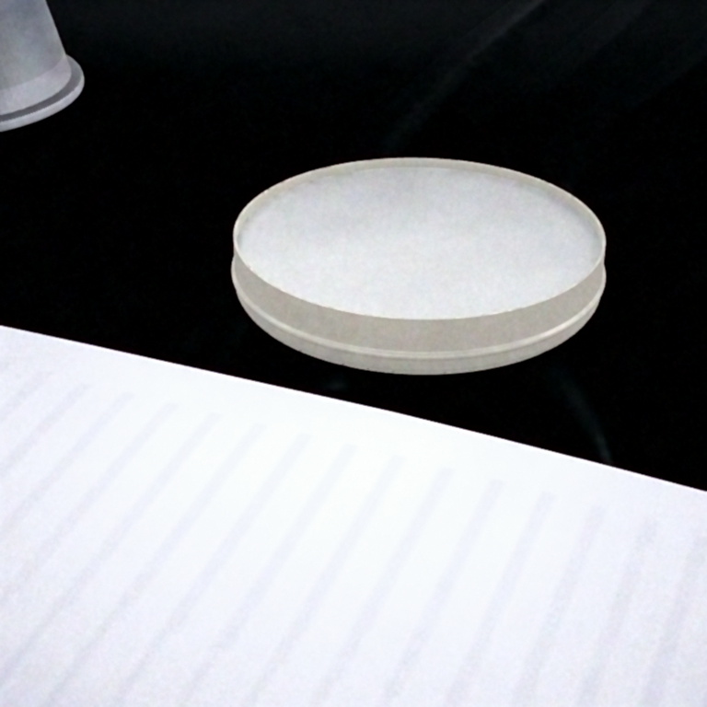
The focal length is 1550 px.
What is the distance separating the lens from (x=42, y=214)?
14.24 inches

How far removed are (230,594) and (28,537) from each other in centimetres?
3.3

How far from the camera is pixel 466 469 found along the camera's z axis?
0.243 meters

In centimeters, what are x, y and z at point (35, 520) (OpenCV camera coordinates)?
(-4.7, 2.5, 23.0)

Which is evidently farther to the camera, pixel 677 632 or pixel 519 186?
pixel 519 186

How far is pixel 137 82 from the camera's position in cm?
43.8

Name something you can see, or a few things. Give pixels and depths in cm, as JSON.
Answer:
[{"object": "off-white disc", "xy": [457, 227], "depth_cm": 32.9}]

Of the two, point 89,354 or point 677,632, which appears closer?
point 677,632

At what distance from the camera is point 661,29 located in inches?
18.83

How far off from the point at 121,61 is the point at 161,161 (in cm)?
7.7

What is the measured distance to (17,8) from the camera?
0.404 m

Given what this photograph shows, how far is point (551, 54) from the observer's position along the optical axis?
459mm

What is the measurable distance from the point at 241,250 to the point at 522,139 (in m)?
0.111

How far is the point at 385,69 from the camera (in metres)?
0.447

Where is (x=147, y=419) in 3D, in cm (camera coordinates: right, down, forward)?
(-3.3, 1.1, 25.3)

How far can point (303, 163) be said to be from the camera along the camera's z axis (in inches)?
15.27

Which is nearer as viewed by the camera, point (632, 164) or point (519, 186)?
point (519, 186)

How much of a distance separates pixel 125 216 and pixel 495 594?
0.567 feet
